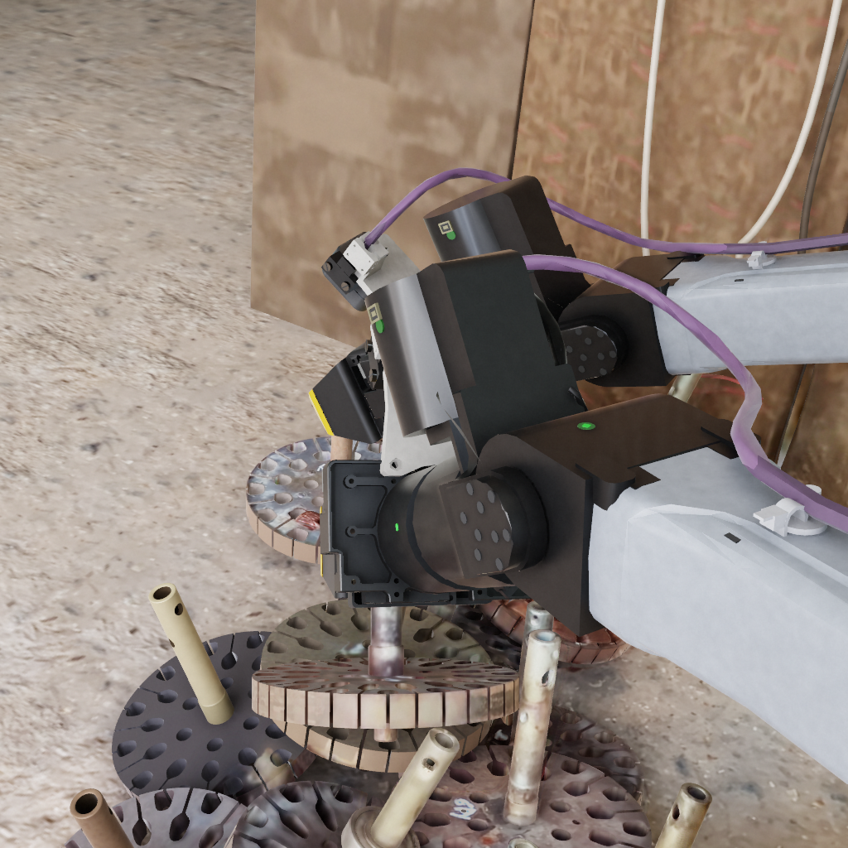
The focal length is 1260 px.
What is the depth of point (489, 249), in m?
0.752
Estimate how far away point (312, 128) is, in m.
1.098
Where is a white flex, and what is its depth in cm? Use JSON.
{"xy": [824, 60], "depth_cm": 81.1}
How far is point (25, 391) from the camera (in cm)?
108.2
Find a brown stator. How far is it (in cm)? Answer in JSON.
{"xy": [349, 699], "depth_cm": 58.9}
